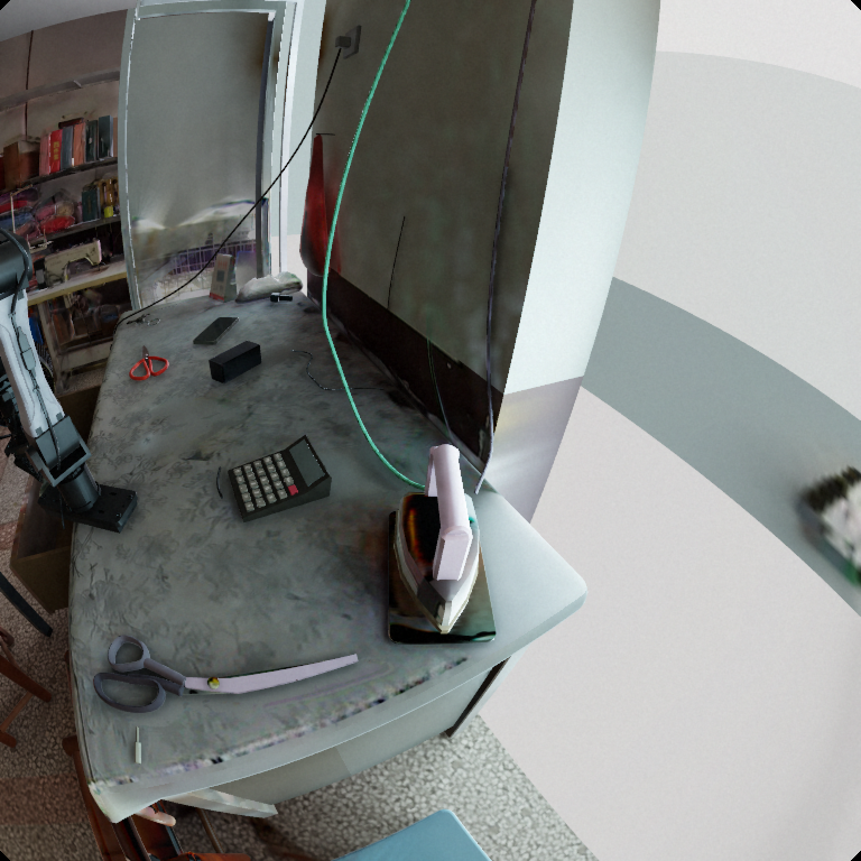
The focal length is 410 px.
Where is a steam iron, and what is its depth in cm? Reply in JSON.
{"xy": [441, 535], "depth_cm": 40.4}
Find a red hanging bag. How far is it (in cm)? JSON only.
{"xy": [309, 257], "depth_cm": 107.0}
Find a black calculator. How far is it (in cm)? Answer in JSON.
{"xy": [261, 485], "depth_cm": 59.1}
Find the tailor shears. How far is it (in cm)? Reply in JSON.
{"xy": [176, 687], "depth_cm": 32.5}
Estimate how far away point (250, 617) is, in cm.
43.1
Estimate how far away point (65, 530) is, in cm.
68.2
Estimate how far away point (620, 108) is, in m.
0.42
